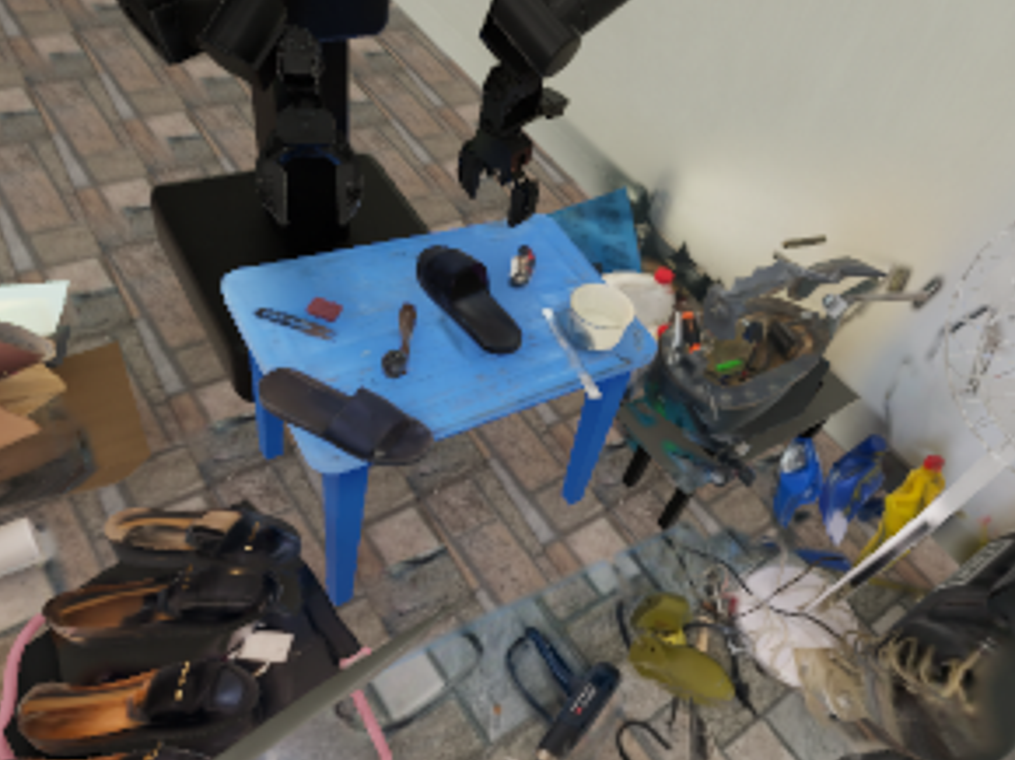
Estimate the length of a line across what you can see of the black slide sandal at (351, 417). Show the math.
Physical span ≈ 28.8 cm
Endpoints: (264, 374), (426, 455)
Apparent span = √((426 - 264)² + (455 - 374)²) = 181 px
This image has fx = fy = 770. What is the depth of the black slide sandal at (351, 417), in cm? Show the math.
Distance = focal length · physical span / apparent span = 770 · 28.8 / 181 = 122.5 cm
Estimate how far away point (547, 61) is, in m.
1.07
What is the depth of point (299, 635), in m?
1.19
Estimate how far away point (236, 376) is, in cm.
162.7
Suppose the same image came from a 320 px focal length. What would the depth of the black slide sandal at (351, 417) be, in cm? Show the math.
Distance = focal length · physical span / apparent span = 320 · 28.8 / 181 = 50.9 cm
